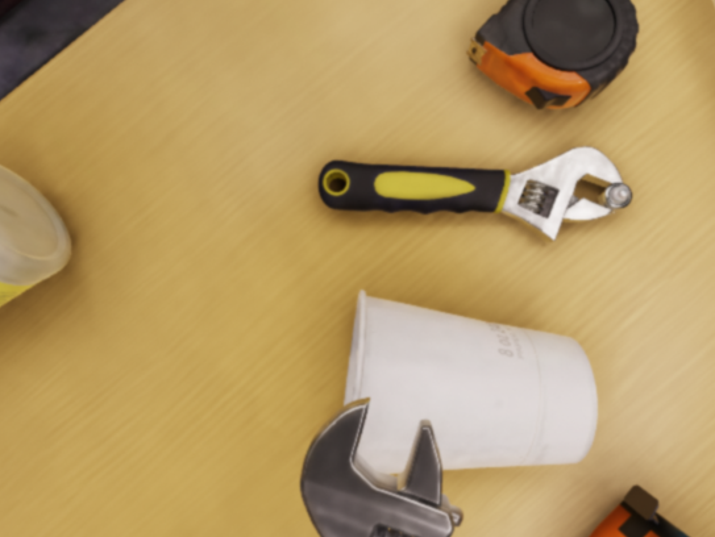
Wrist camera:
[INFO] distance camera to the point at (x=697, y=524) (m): 0.260
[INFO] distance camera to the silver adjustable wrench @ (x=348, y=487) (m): 0.130
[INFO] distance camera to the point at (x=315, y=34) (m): 0.277
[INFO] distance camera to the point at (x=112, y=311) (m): 0.289
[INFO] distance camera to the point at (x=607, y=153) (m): 0.262
